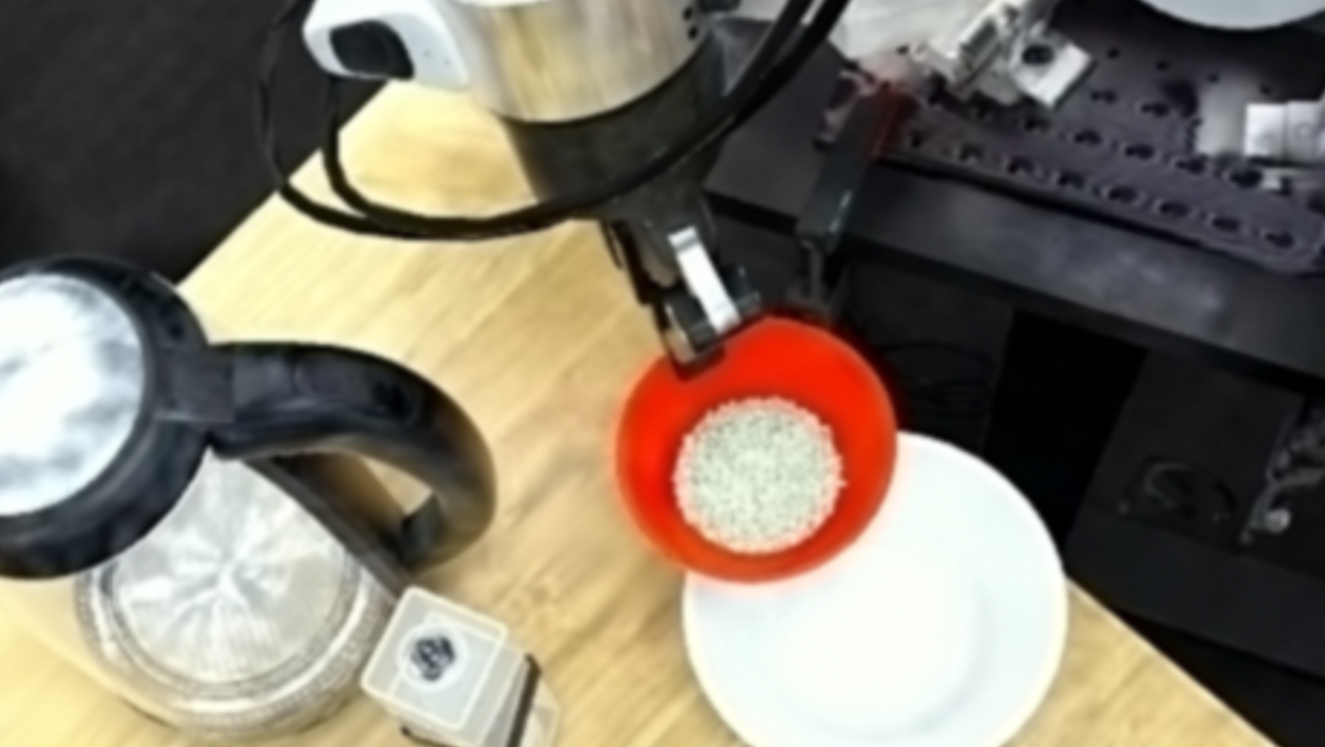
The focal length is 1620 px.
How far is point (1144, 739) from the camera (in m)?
0.69
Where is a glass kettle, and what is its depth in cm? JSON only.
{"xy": [177, 534], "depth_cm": 57.9}
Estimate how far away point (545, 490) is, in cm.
78.2
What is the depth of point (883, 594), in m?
0.73
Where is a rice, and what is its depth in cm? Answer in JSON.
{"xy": [762, 453], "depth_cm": 66.7}
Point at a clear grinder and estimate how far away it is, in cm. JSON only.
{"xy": [478, 673], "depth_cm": 60.2}
